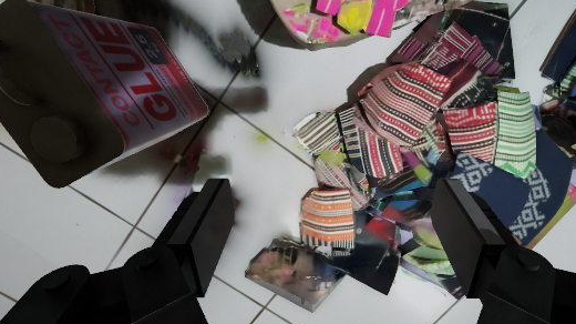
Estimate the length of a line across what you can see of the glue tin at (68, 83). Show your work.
Real span ≈ 24.4 cm
Edge pixels: (3, 127), (154, 26)
Span in the image = √((154 − 3)² + (127 − 26)²) = 182 px
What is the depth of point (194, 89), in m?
0.52
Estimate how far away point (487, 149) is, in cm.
42.2
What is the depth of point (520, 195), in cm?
43.4
